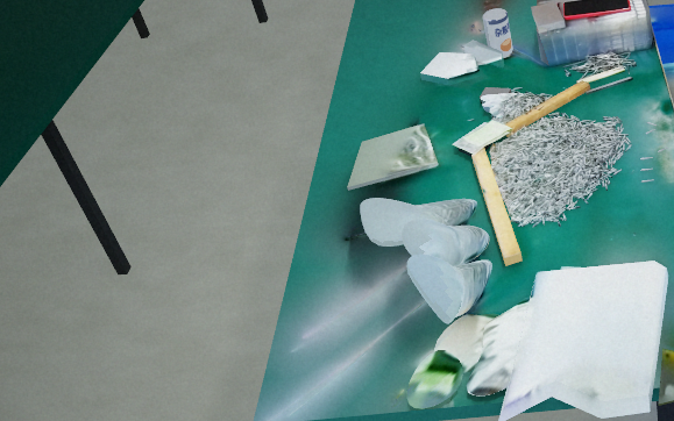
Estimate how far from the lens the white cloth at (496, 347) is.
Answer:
1.72 m
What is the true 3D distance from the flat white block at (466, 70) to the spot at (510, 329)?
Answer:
0.96 m
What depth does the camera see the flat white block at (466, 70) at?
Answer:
2.49 m
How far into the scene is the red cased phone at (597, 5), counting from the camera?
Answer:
2.39 m
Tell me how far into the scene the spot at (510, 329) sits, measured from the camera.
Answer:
1.74 m
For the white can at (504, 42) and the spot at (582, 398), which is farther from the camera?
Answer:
the white can at (504, 42)
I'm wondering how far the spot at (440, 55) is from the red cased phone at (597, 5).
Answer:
0.44 m
